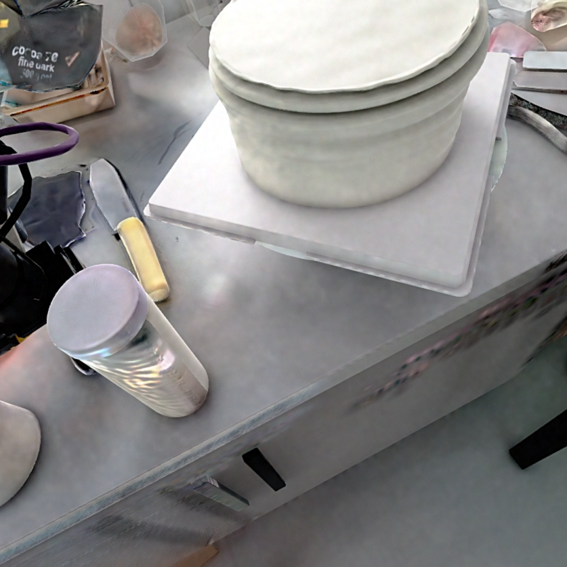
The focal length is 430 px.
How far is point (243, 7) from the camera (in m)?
0.369
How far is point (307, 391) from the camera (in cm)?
41.1
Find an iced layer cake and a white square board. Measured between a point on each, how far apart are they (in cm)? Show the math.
Iced layer cake: pixel (284, 47), depth ≈ 31.7 cm
White square board: pixel (413, 248), depth ≈ 32.8 cm
Offset across the image ≈ 17.9 cm
Depth offset = 32.8 − 31.7 = 1.1 cm
Distance = √(offset across the image² + depth offset²) = √(17.9² + 1.1²) = 17.9 cm
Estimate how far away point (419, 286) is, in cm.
32.3
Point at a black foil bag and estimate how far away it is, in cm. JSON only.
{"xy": [38, 37], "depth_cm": 63.5}
